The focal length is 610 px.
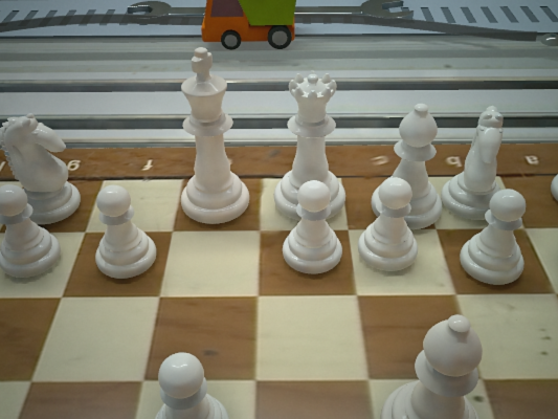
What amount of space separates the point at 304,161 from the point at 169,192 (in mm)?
46

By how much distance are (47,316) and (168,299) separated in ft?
0.099

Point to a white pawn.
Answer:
(129, 243)

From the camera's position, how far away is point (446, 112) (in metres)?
0.262

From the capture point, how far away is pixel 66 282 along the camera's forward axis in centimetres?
16.2

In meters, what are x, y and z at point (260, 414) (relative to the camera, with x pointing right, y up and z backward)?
(-0.004, -0.044, -0.131)

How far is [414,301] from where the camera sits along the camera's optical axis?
0.156 metres

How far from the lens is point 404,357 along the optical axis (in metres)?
0.142

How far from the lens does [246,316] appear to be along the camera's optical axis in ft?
0.499

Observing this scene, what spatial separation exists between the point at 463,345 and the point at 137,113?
196mm

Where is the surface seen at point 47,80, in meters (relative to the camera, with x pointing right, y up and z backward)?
(-0.110, 0.061, -0.287)

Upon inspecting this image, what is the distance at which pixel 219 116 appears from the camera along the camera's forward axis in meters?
0.165

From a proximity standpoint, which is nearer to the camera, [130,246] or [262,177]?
[130,246]

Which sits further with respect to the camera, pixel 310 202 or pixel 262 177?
pixel 262 177

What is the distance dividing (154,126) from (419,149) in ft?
0.459

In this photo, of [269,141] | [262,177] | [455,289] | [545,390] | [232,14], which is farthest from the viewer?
[232,14]

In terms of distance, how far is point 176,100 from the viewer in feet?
0.892

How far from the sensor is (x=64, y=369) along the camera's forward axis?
14.0 cm
